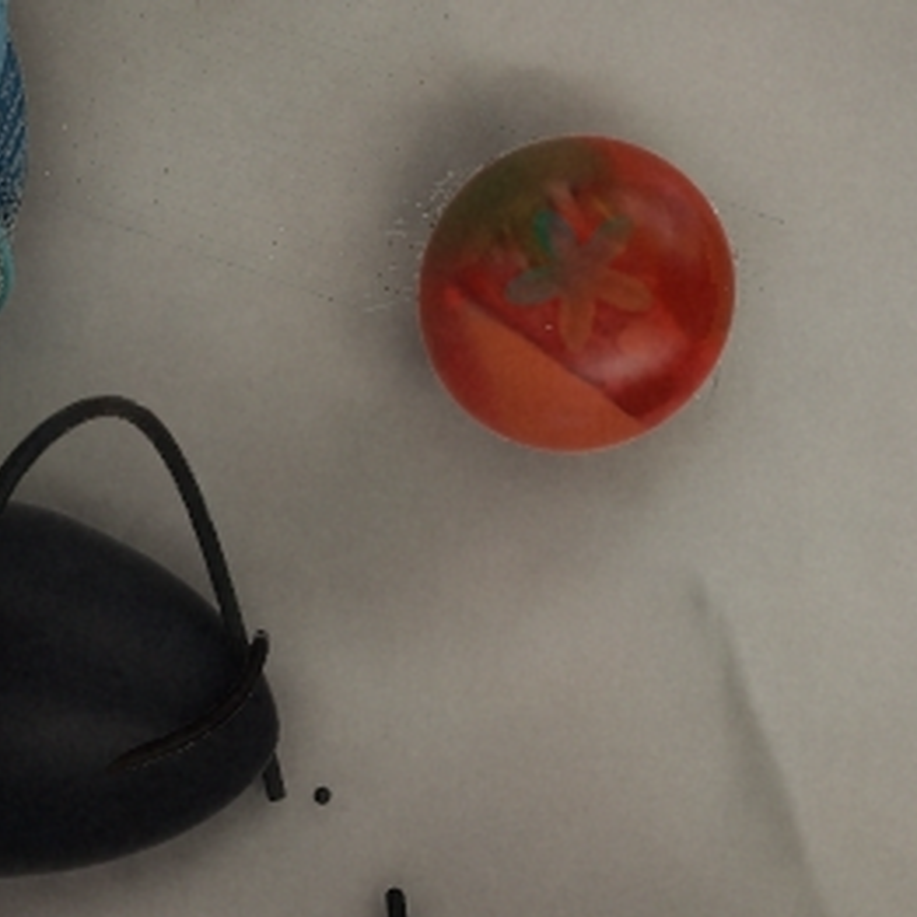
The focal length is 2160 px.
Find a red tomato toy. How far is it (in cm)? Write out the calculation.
Pixel: (624, 334)
Opposite edges: (416, 292), (735, 292)
Span in pixels = 735 - 416 = 319 px
True span ≈ 6.0 cm
Depth = focal length * true span / span in pixels = 2160 * 6.0 / 319 = 40.6 cm
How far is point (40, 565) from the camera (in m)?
0.410
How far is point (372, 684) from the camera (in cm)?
44.2
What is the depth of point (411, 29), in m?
0.457
